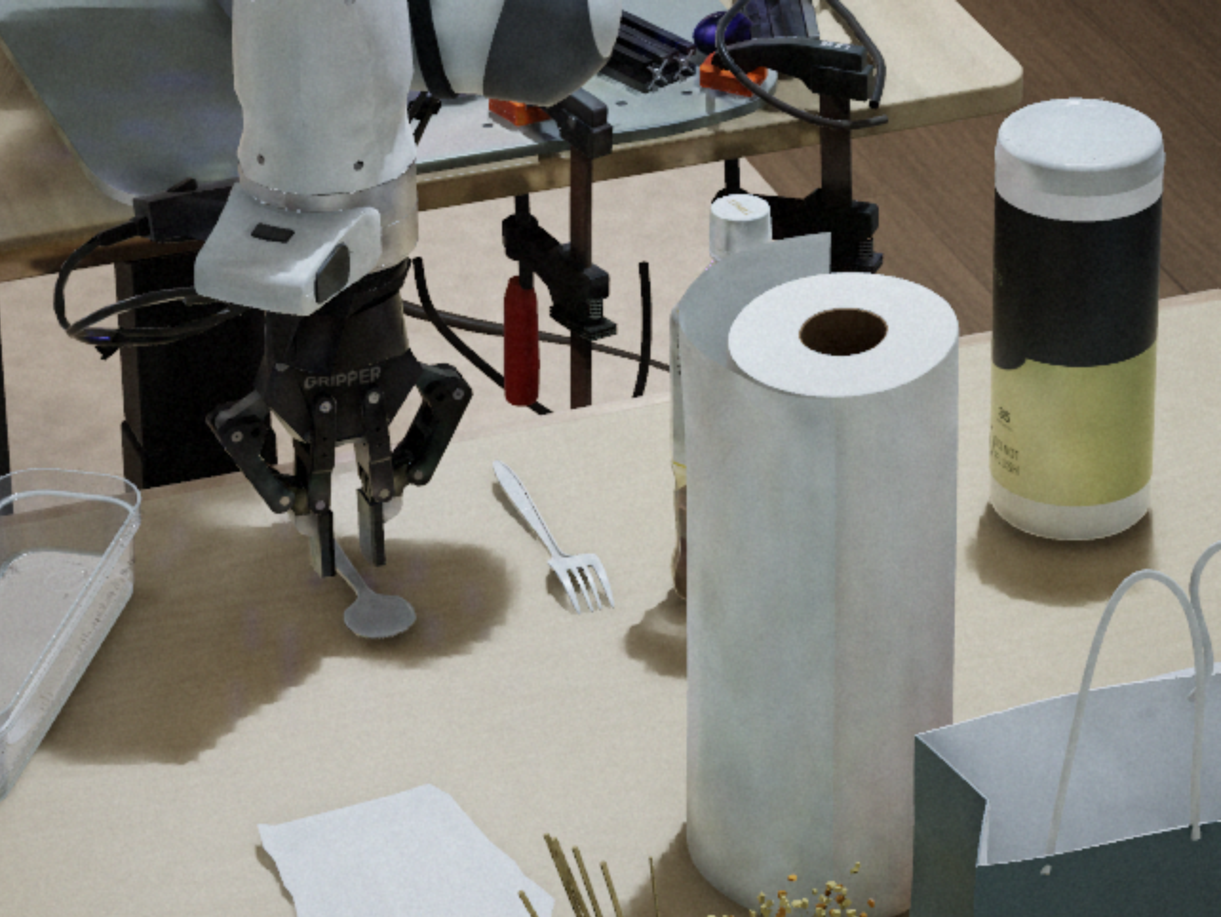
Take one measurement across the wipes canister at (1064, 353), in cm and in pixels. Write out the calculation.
Actual span ≈ 8.4 cm
Edges: (991, 351), (1156, 356)
Span in pixels = √((1156 − 991)² + (356 − 351)²) = 165 px
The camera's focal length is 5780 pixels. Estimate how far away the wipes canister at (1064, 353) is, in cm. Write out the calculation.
Depth = focal length × actual span / span in pixels = 5780 × 8.4 / 165 = 294.3 cm
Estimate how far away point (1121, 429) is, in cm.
294.4
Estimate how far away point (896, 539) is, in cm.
257.6
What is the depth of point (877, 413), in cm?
254.0
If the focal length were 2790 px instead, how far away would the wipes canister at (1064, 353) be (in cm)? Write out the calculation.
Depth = focal length × actual span / span in pixels = 2790 × 8.4 / 165 = 142.0 cm
